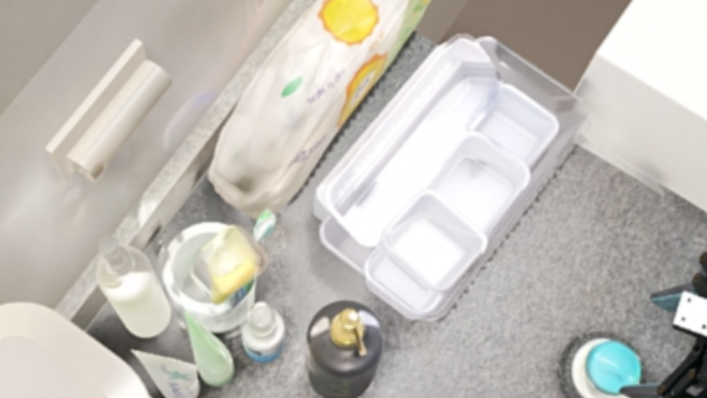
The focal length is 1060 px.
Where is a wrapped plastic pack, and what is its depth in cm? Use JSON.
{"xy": [267, 117], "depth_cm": 103.6}
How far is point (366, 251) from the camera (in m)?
1.101
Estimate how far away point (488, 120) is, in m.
1.145
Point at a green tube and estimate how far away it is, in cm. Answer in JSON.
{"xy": [208, 354], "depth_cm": 94.2}
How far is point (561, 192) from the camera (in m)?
1.128
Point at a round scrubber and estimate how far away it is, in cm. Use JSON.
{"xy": [597, 351], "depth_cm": 102.0}
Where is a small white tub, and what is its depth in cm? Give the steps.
Location: (408, 239)
Edge pixels: (399, 213), (465, 272)
Span in pixels = √((465 − 399)² + (272 − 213)²) = 89 px
Actual span ≈ 8.4 cm
Depth = focal length × actual span ÷ span in pixels = 1060 × 8.4 ÷ 89 = 100.0 cm
